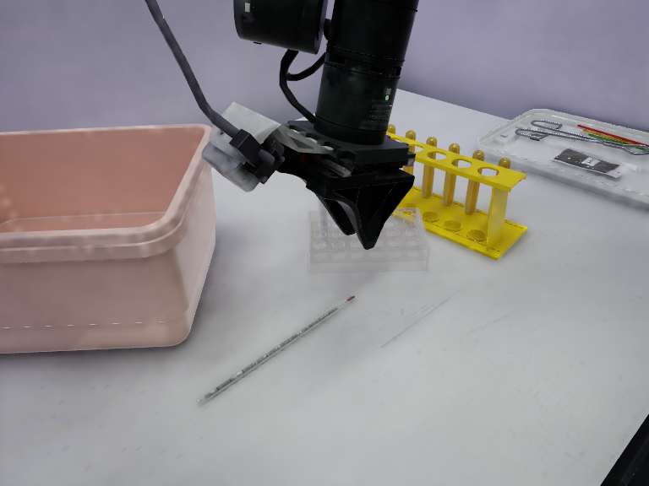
Question: I'd like the distance from the camera to the glass thermometer at (x=306, y=327). A rough figure will do.
Answer: 43 centimeters or so.

Question: I'd like the distance from the camera to the small bag at (x=575, y=155). A rough figure will do.
Answer: 66 centimeters or so.

Question: I'd like the distance from the camera to the spot at pixel (x=627, y=156). A rough figure will do.
Answer: 66 centimeters or so.

